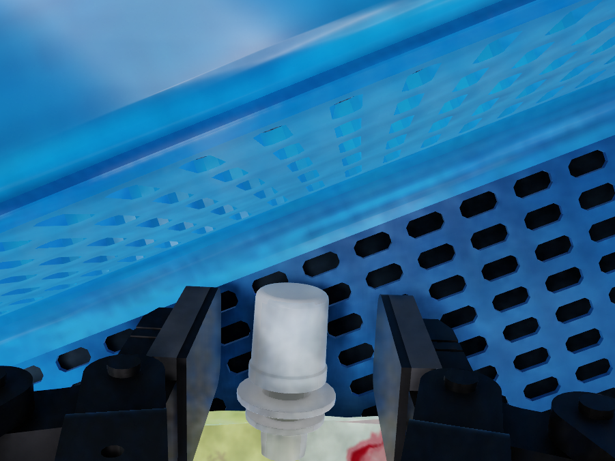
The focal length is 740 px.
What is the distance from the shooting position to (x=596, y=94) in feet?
0.49

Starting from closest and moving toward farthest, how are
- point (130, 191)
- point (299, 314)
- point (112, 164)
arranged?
1. point (112, 164)
2. point (130, 191)
3. point (299, 314)

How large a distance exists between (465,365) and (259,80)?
0.09 m

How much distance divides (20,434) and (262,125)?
0.07 m

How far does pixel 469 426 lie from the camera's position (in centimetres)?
10.0

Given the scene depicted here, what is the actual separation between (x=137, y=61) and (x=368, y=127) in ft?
0.15

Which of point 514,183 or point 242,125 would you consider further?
point 514,183

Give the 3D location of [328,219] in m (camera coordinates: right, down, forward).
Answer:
(0.004, -0.002, 0.157)

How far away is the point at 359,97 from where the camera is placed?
0.246ft

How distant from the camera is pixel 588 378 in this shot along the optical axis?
16.8cm

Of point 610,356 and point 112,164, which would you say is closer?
point 112,164

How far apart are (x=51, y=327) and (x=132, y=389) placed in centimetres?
6.5

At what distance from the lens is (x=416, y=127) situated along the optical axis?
0.11 meters

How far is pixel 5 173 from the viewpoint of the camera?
56 mm

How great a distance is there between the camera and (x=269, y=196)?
128 mm

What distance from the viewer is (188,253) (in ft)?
0.51

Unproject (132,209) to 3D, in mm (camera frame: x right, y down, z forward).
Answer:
(-20, -2, 86)

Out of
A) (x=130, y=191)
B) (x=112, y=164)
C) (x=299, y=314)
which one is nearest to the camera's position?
(x=112, y=164)

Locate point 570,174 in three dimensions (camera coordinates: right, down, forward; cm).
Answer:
(5.6, -1.2, 15.9)

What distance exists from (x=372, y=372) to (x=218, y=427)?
3.6 centimetres

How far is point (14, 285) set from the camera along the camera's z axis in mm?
116

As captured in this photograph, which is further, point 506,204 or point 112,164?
point 506,204

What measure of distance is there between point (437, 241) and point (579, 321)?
0.04 metres
